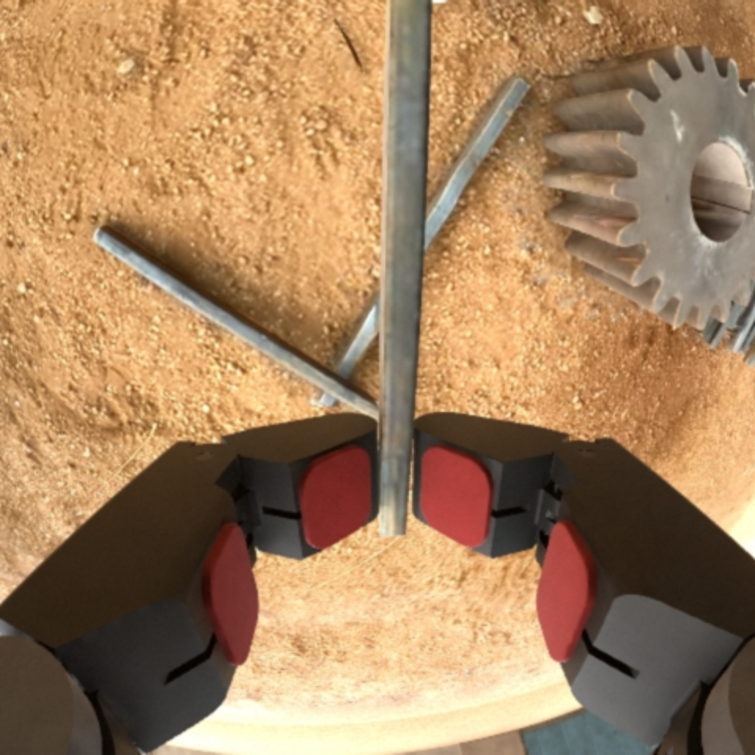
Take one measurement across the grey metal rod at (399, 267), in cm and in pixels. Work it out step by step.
Actual size ≈ 1.2 cm
Opposite edges: (380, 267), (422, 268)
Size in pixels = sqrt((422 - 380)^2 + (268 - 267)^2) = 42 px
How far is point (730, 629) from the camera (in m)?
0.039
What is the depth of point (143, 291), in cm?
22.8
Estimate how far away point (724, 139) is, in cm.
14.0
